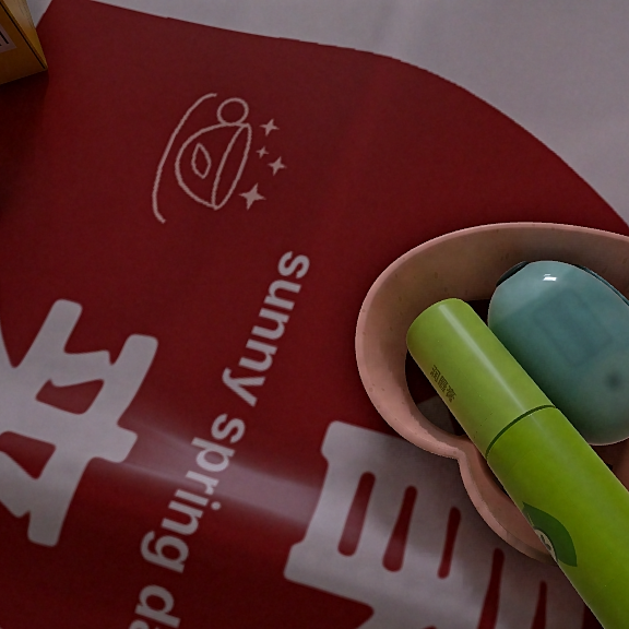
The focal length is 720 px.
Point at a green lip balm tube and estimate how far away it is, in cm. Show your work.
Position in the image: (474, 401)
Edges: (441, 396), (505, 347)
Apparent size = √((505 - 441)² + (396 - 347)²) = 81 px
True size ≈ 1.6 cm
Depth = focal length · true size / apparent size = 720 · 1.6 / 81 = 14.2 cm
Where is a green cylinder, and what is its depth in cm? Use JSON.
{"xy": [582, 510], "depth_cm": 12.0}
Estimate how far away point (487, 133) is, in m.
0.180
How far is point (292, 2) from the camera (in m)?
0.194
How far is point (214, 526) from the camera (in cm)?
14.2
